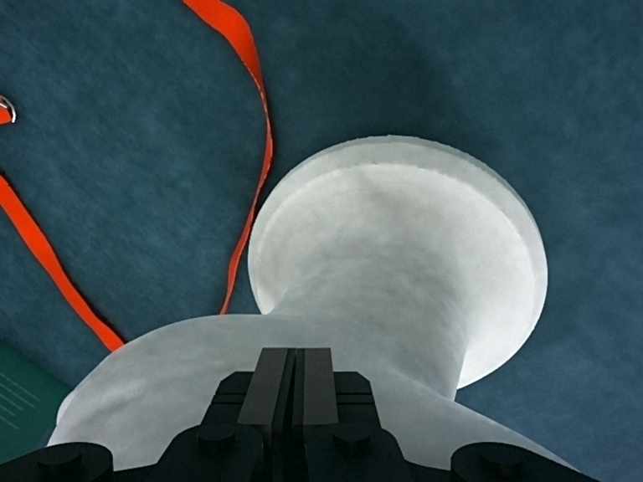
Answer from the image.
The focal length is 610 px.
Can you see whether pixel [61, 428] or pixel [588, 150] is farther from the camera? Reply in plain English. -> Pixel [588, 150] is further.
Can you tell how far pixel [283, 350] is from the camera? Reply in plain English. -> The depth is 0.118 metres.
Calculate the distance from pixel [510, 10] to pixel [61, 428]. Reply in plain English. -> About 0.270 metres, straight-line.
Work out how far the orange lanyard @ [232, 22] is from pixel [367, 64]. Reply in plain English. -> Roughly 0.075 metres.
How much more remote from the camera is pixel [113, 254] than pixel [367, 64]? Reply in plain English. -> Something like 0.094 metres.
